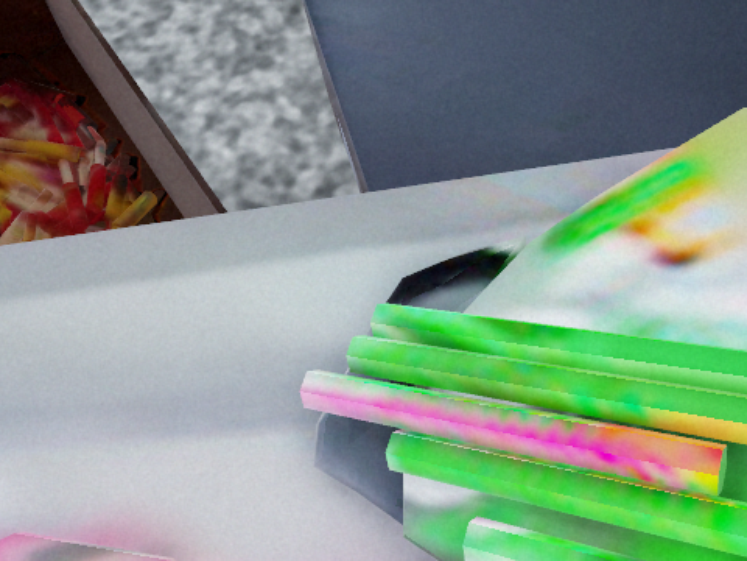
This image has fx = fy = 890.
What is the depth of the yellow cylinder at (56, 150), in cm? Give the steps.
Real size: about 4.6 cm
Edge pixels: (26, 146), (79, 154)
Apparent size = sqrt((79 - 26)^2 + (154 - 146)^2) = 54 px
Distance = focal length * real size / apparent size = 890 * 4.6 / 54 = 75.8 cm
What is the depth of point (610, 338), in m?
0.203
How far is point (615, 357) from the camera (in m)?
0.201
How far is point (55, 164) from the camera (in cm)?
77.8
